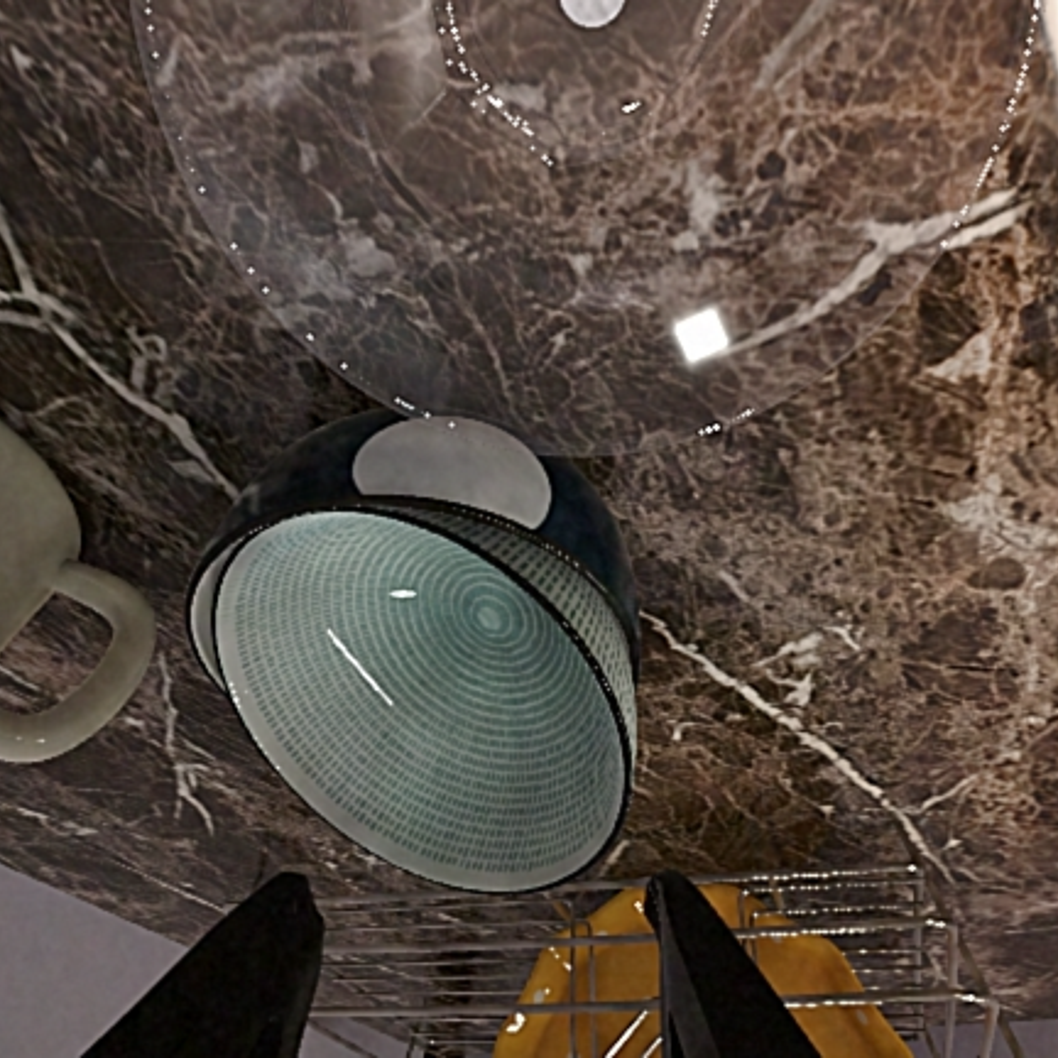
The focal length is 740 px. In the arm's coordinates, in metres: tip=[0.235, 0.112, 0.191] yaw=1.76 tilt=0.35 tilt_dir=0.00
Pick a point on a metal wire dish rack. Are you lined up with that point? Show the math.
Metal wire dish rack: pixel (997, 1015)
Spot straight below the gripper: (558, 327)
Offset right in the picture ≈ 0.178 m
Offset up in the picture ≈ -0.240 m
Picture right, in the arm's axes = (cos(yaw), sin(yaw)) = (cos(1.76), sin(1.76)) = (-0.188, 0.982)
Picture up, in the arm's axes = (-sin(yaw), cos(yaw)) = (-0.982, -0.188)
Move = offset right × picture right + offset up × picture up = 0.178 × (-0.188, 0.982) + (-0.240) × (-0.982, -0.188) = (0.202, 0.220) m
New position = tip + move = (0.235, 0.112) + (0.202, 0.220) = (0.437, 0.332) m
Length of the move = √(0.202² + 0.220²) = 0.299 m
Lined up (within 0.02 m)? 0.299 ≥ 0.02, so no
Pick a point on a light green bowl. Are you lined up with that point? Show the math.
Light green bowl: pixel (476, 630)
Spot straight below the gripper: (558, 327)
Offset right in the picture ≈ -0.022 m
Offset up in the picture ≈ -0.082 m
Picture right, in the arm's axes = (cos(yaw), sin(yaw)) = (cos(1.76), sin(1.76)) = (-0.188, 0.982)
Picture up, in the arm's axes = (-sin(yaw), cos(yaw)) = (-0.982, -0.188)
Move = offset right × picture right + offset up × picture up = -0.022 × (-0.188, 0.982) + (-0.082) × (-0.982, -0.188) = (0.085, -0.006) m
New position = tip + move = (0.235, 0.112) + (0.085, -0.006) = (0.320, 0.106) m
Length of the move = √(0.085² + (-0.006)²) = 0.085 m
Lined up (within 0.02 m)? 0.085 ≥ 0.02, so no
